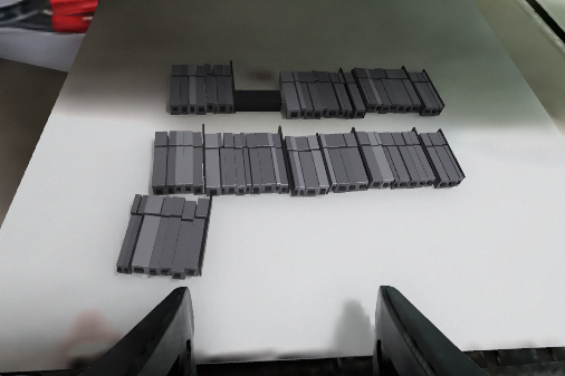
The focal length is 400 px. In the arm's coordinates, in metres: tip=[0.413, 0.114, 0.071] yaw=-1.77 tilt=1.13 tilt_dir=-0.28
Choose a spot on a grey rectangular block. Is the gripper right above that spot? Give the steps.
Grey rectangular block: at (144, 261)
Where the gripper would land: (275, 322)
Offset right in the picture ≈ -0.036 m
Offset up in the picture ≈ 0.013 m
Picture right, in the arm's axes = (cos(yaw), sin(yaw)) = (cos(-1.77), sin(-1.77)) = (-0.198, -0.980)
Picture up, in the arm's axes = (-sin(yaw), cos(yaw)) = (0.980, -0.198)
Move = offset right * picture right + offset up * picture up = -0.036 * (-0.198, -0.980) + 0.013 * (0.980, -0.198) = (0.020, 0.033) m
Goal = tip + move = (0.413, 0.114) + (0.020, 0.033) = (0.433, 0.147) m
Length of the move = sqrt(0.020^2 + 0.033^2) = 0.039 m
Lined up (within 0.02 m)? 0.039 >= 0.02, so no
